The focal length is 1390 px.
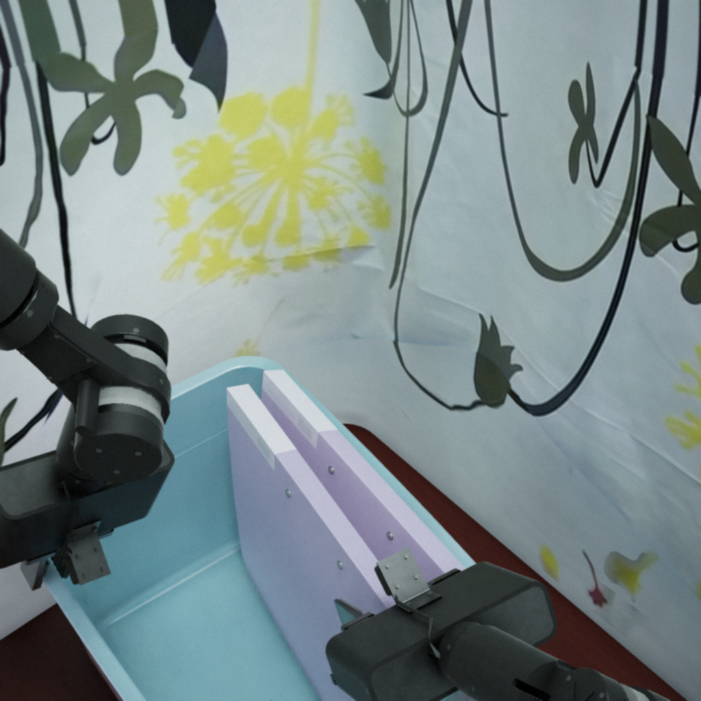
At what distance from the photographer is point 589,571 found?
129.9 cm

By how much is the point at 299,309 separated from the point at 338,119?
23.4 cm

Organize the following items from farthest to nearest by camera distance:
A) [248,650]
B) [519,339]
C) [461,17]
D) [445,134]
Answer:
[248,650]
[519,339]
[445,134]
[461,17]

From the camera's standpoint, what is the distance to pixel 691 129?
2.976 feet

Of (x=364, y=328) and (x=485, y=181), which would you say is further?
(x=364, y=328)

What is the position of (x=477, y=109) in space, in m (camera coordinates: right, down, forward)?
(0.100, -0.190, 1.091)

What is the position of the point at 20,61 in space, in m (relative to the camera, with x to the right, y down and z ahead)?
(-0.238, -0.208, 1.001)

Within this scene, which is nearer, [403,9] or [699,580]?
[403,9]

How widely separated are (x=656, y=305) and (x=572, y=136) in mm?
140

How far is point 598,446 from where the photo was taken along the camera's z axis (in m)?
1.170

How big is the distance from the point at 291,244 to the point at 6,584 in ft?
1.394

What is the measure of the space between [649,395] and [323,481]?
29.7 centimetres

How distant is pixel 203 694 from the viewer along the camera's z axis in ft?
4.272

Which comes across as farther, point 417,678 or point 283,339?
point 283,339

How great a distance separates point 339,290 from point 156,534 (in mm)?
297

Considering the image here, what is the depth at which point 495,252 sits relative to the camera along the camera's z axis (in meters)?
1.179

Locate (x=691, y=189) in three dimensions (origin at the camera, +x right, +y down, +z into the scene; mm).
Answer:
(230, -109, 935)

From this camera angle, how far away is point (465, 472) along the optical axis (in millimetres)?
1406

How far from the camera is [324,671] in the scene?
1244 millimetres

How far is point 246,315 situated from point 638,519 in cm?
42.9

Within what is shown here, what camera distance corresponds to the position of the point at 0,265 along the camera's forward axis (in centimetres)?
80.3

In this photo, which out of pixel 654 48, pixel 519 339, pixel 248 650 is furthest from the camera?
pixel 248 650

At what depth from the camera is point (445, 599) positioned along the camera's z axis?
98.0cm
